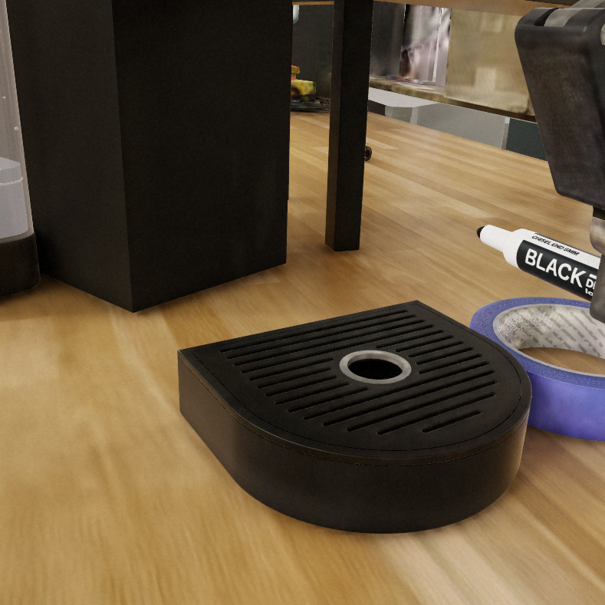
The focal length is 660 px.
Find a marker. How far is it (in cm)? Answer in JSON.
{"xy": [532, 260], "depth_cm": 26.8}
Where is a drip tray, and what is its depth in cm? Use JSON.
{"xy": [290, 461], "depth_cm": 20.8}
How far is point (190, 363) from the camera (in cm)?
24.8
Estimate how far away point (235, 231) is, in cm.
40.0
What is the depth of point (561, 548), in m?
0.214
